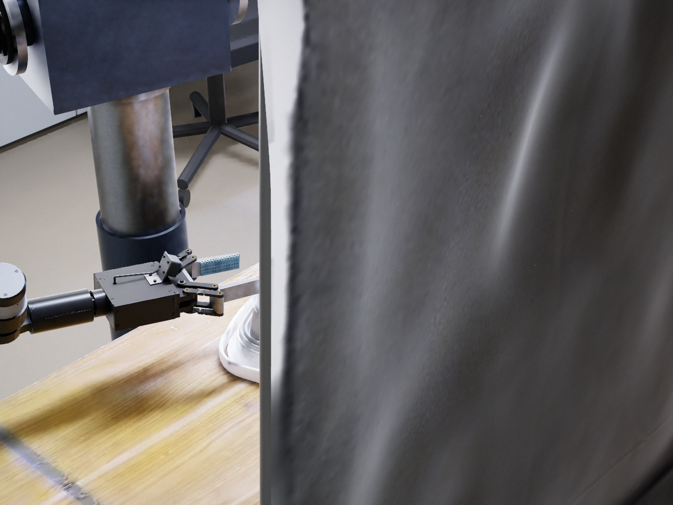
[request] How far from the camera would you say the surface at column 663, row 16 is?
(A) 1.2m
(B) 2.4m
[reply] (A) 1.2m
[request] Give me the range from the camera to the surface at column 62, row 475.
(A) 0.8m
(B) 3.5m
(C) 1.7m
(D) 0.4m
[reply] (C) 1.7m
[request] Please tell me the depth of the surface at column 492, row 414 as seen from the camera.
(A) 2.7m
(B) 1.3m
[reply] (B) 1.3m
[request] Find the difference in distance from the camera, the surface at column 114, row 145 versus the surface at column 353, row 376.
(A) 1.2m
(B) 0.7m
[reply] (A) 1.2m
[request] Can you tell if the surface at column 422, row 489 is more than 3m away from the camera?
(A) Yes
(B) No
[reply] (B) No
